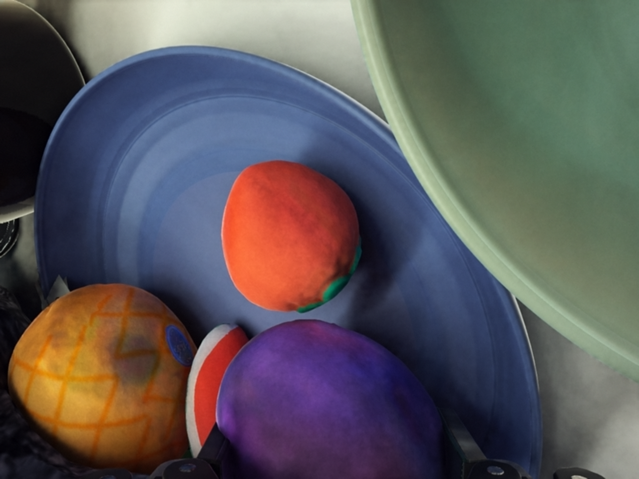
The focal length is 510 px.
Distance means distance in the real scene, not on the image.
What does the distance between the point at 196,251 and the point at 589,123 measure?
0.596 ft

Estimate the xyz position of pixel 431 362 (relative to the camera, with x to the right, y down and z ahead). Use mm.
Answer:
(44, 49, 200)

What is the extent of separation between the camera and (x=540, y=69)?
112mm

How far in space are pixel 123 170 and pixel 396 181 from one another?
0.467ft

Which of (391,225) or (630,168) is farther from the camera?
(391,225)

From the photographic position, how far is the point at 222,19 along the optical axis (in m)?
0.203

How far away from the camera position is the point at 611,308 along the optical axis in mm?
87

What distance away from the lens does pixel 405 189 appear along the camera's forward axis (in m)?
0.176

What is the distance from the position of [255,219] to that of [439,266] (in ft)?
0.228

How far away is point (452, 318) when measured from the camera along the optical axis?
18.8cm

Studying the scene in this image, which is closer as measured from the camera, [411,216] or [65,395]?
[411,216]

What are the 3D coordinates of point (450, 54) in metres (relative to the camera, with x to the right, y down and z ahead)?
(0.025, -0.035, 0.096)

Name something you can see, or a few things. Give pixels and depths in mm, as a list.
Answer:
- red toy strawberry [287, 207]: 159 mm

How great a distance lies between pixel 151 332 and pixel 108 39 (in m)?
0.138

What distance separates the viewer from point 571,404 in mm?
182

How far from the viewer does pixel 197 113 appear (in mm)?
213

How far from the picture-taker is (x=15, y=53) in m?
0.223

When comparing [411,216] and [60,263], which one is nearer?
[411,216]
